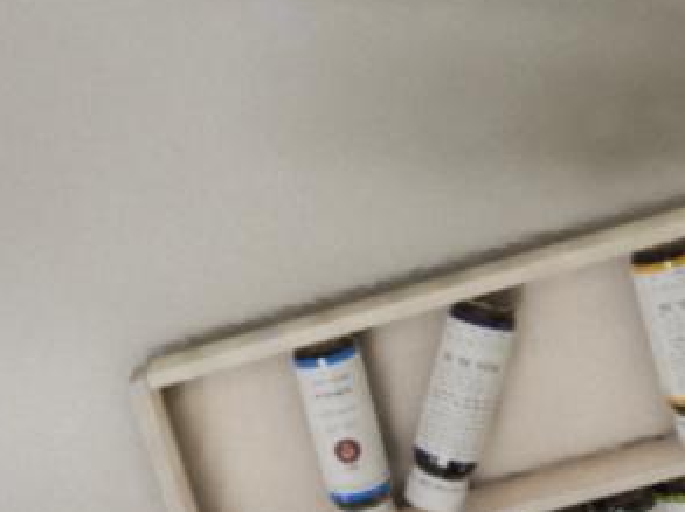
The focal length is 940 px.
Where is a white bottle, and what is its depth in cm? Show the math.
Location: (459, 354)
Edges: (441, 476), (487, 301)
Apparent size = √((487 − 441)² + (476 − 301)²) = 181 px
Physical size ≈ 6.5 cm
Depth = focal length × physical size / apparent size = 940 × 6.5 / 181 = 33.8 cm
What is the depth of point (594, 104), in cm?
33.4
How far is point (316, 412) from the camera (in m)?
0.34
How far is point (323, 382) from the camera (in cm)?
33.0
